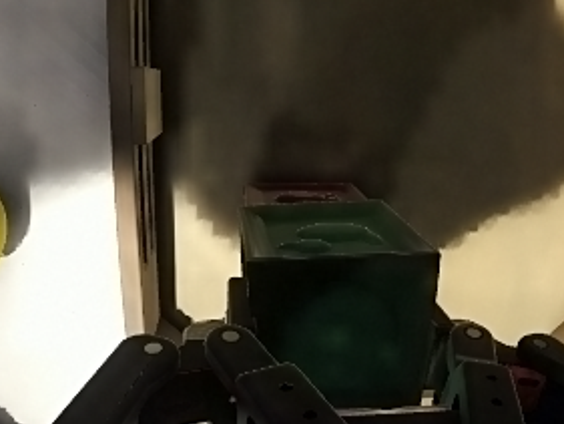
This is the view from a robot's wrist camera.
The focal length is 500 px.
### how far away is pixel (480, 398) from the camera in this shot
Approximately 8.6 cm.

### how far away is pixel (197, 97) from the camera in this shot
Approximately 22.7 cm.

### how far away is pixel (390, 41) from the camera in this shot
Approximately 23.1 cm.

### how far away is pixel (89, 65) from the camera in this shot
Approximately 22.2 cm.

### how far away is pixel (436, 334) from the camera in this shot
Approximately 13.1 cm.

